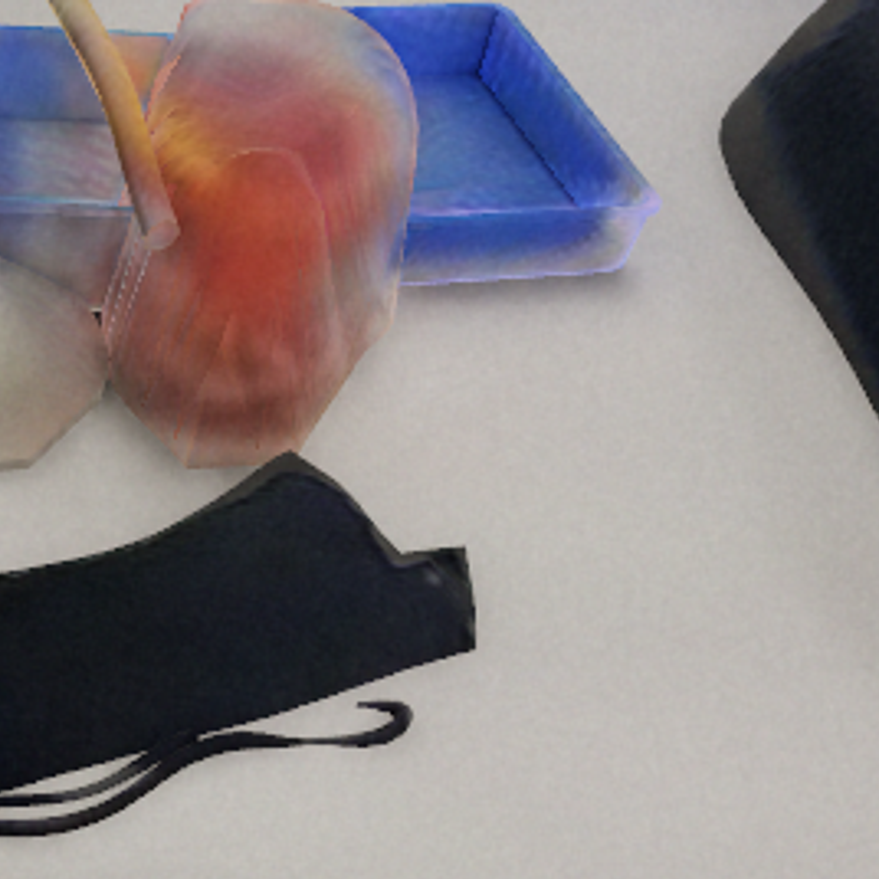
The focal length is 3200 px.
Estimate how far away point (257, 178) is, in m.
1.223
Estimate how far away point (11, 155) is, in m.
1.449
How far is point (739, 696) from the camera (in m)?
1.155
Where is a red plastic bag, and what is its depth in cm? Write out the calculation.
Location: (244, 346)
Edge pixels: (124, 237), (412, 190)
Size in the image = √((412 - 124)² + (237 - 190)²) = 292 px
Physical size ≈ 12.1 cm
Depth = focal length · physical size / size in the image = 3200 · 12.1 / 292 = 132.6 cm
